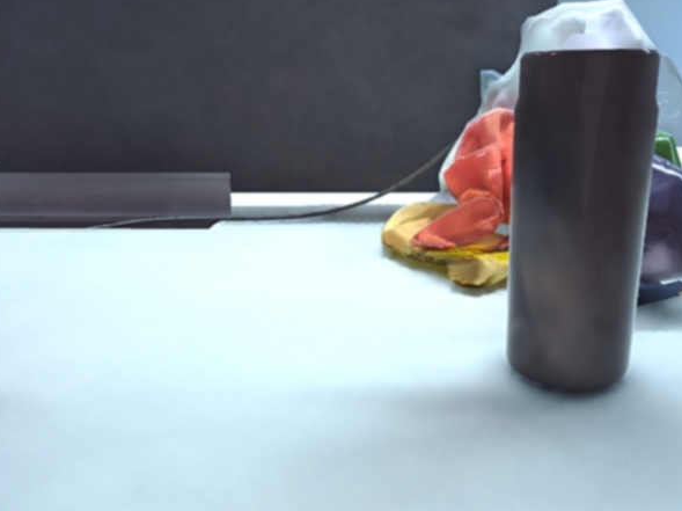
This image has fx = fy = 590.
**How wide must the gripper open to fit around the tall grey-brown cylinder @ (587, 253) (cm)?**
7.0 cm

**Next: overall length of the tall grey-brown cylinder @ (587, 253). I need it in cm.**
17.6 cm

